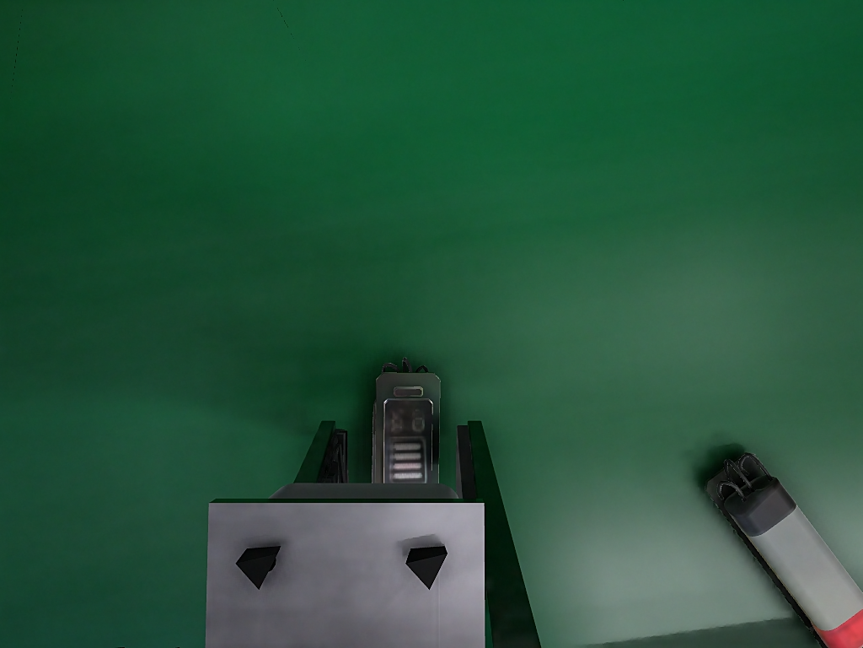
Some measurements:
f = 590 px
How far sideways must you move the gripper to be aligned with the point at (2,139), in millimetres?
Left: 122 mm.
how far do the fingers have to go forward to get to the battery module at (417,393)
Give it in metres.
0.010 m.
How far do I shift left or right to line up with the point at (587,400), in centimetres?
Right: 5.7 cm.
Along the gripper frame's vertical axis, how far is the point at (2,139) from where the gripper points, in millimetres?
Up: 82 mm.
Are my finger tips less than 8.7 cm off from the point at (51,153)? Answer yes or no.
No.
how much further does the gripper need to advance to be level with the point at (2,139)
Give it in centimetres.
4.5 cm.
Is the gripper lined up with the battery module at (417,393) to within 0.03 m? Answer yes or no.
Yes.
